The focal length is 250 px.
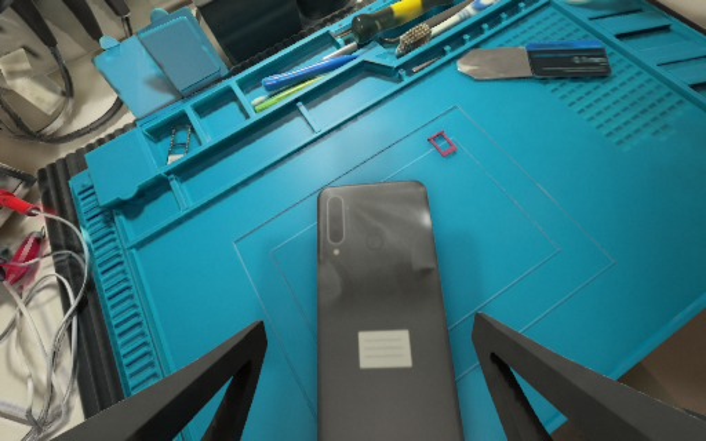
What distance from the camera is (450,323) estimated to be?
14.7 centimetres

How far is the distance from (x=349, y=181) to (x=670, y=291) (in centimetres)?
20.2

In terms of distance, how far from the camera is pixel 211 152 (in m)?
0.19

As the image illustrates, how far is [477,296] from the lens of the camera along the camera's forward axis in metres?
0.15

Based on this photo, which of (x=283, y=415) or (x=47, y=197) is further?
(x=47, y=197)

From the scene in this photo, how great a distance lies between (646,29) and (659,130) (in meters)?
0.09

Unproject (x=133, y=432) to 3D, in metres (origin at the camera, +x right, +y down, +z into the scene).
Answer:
(-0.043, 0.041, 0.048)

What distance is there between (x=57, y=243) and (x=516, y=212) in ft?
1.10

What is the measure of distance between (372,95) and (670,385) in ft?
3.71

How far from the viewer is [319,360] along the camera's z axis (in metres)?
0.14

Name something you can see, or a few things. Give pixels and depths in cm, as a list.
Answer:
- toothbrush [475,7]: 21.0 cm
- dark phone [370,302]: 14.6 cm
- black grooved strip [109,390]: 15.4 cm
- compartment lid [186,43]: 19.1 cm

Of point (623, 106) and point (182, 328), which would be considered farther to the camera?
point (623, 106)

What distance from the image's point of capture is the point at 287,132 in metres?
0.20

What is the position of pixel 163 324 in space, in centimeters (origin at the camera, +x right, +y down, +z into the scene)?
(-12.4, 6.8, 16.1)

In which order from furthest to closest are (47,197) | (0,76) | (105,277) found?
(0,76) > (47,197) > (105,277)

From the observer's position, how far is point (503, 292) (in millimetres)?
149

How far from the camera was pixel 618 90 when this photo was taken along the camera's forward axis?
18.5cm

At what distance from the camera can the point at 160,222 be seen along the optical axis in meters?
0.18
